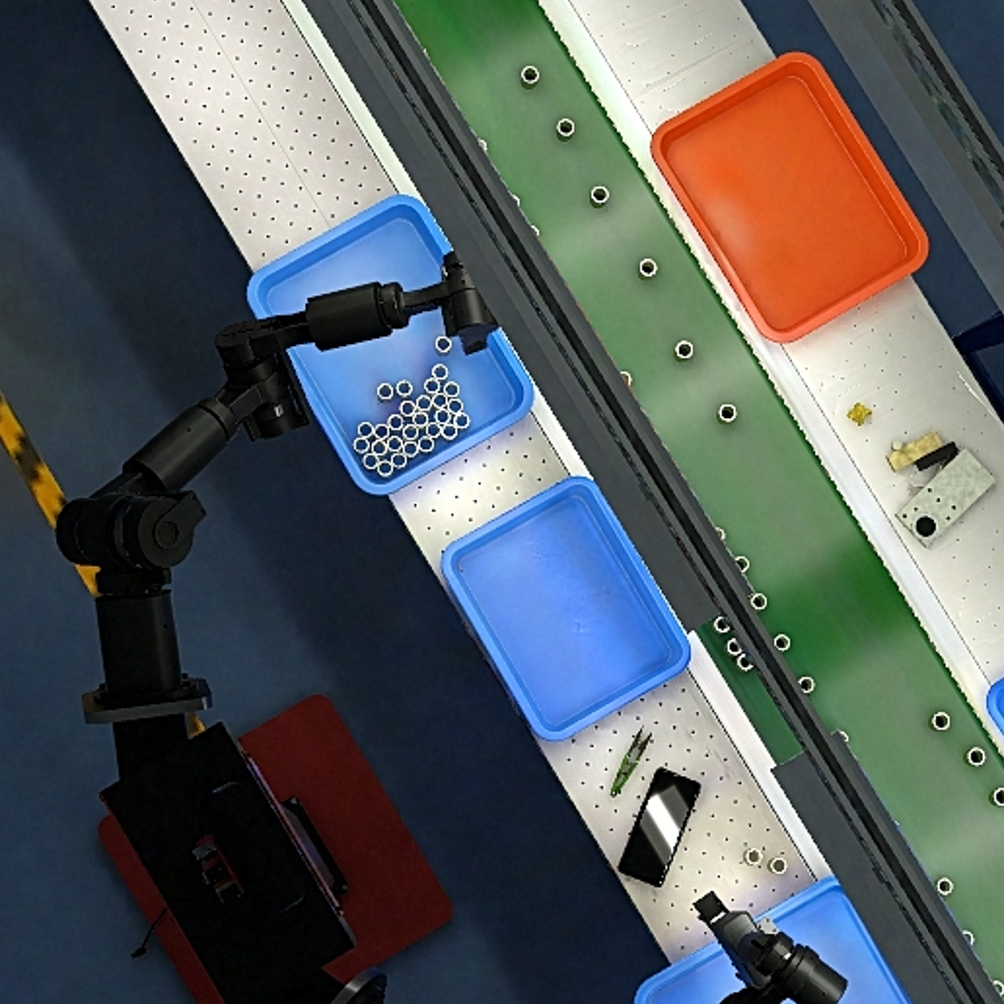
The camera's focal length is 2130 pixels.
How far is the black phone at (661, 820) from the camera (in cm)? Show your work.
Physical span ≈ 16.5 cm
Opposite edges: (638, 879), (680, 774)
Span in pixels = √((680 - 638)² + (879 - 774)²) = 113 px
Depth = focal length × physical span / span in pixels = 2130 × 16.5 / 113 = 311.0 cm
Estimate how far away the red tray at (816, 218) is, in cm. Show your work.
Physical span ≈ 38.3 cm
Opposite edges: (723, 89), (856, 305)
Span in pixels = √((856 - 723)² + (305 - 89)²) = 254 px
Depth = focal length × physical span / span in pixels = 2130 × 38.3 / 254 = 321.2 cm
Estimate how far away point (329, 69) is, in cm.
320.0
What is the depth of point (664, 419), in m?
3.20
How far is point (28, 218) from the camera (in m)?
3.87
